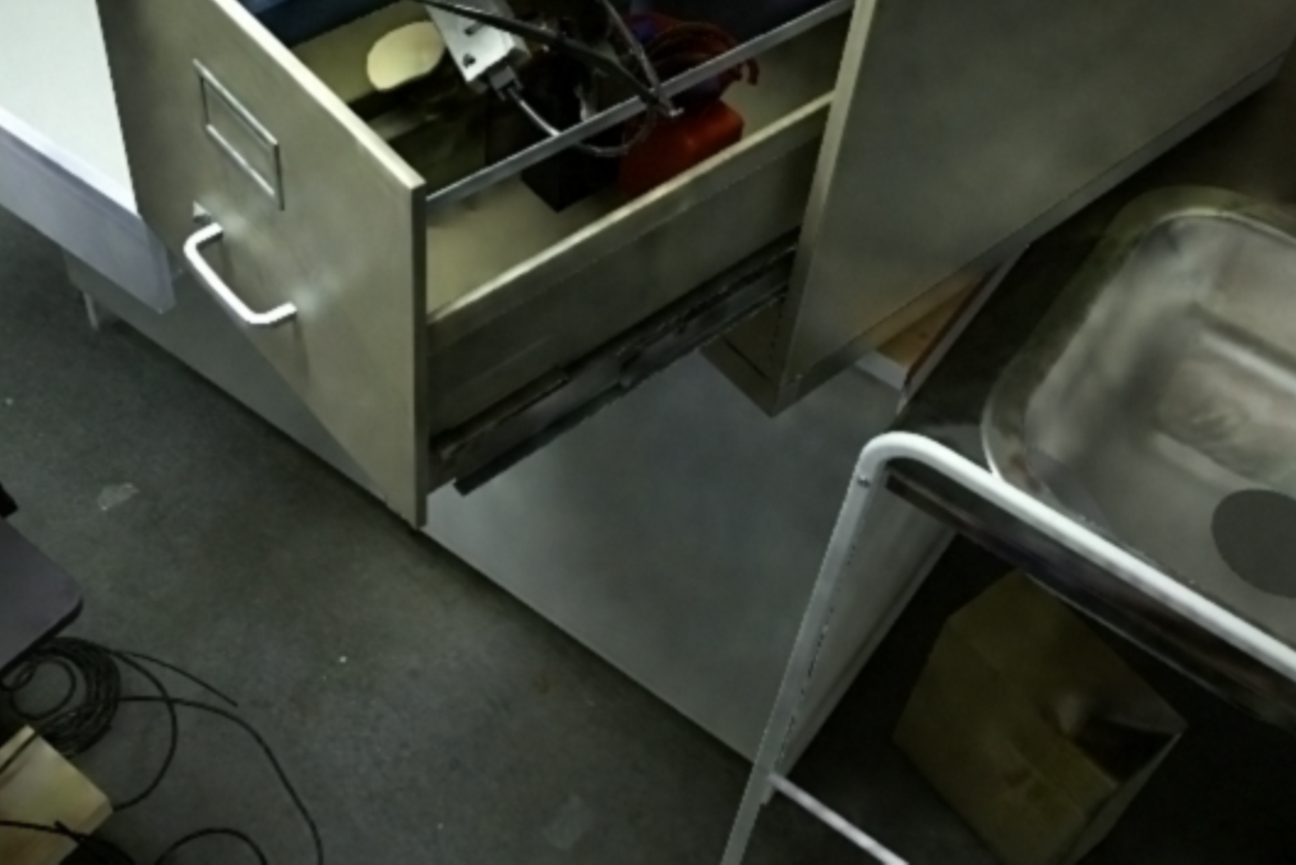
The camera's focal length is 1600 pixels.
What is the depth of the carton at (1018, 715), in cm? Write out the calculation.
Actual size ≈ 30.2 cm
Edges: (938, 636), (1119, 816)
Size in pixels = sqrt((1119 - 938)^2 + (816 - 636)^2) = 255 px
Distance from the camera = focal length * actual size / size in pixels = 1600 * 30.2 / 255 = 189.5 cm
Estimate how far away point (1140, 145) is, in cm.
145.0
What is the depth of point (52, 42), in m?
1.690
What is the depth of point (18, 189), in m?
1.511
